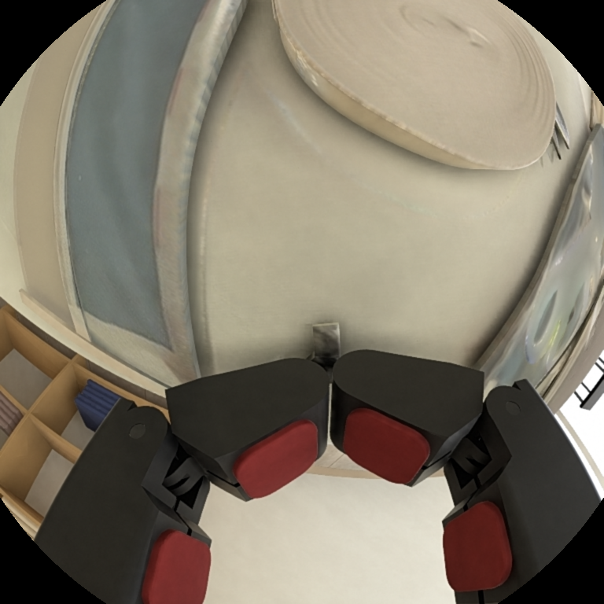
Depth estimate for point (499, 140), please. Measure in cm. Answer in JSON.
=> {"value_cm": 5}
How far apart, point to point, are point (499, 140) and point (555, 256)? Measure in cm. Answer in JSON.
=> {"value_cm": 8}
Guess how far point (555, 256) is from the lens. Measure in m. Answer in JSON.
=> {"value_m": 0.08}
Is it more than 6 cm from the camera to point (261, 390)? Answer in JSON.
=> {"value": true}
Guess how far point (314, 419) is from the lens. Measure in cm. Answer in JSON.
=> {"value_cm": 7}
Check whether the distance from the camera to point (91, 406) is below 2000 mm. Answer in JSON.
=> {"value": true}
